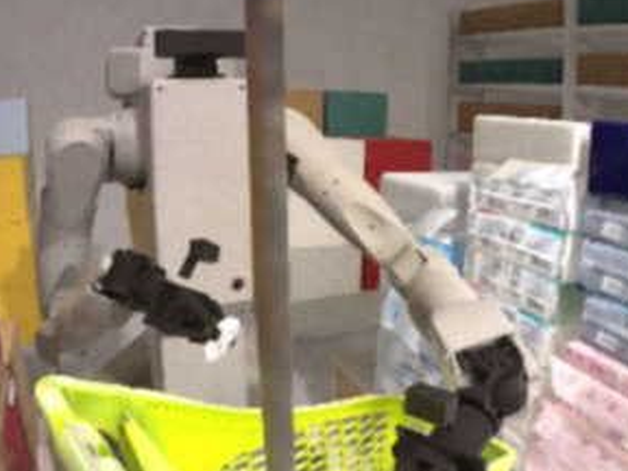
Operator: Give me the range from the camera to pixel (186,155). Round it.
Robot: About 93cm
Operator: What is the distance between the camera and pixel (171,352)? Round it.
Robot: About 105cm
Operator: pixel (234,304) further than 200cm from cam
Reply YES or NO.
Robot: NO
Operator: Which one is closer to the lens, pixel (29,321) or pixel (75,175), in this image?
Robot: Pixel (75,175)
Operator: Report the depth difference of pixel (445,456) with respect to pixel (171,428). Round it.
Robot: About -15cm
